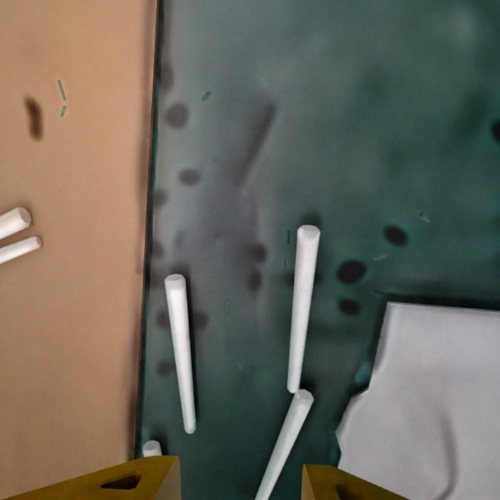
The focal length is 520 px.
Along the tool axis, the white tapered stick at [308, 249] sits beyond the tool tip by 0.060 meters.
Along the tool axis, pixel [456, 222] sits beyond the tool tip by 0.066 meters.
Along the tool axis, pixel [15, 200] sits beyond the tool tip by 0.064 meters.
Along the tool axis, pixel [274, 263] sits beyond the tool tip by 0.067 meters.
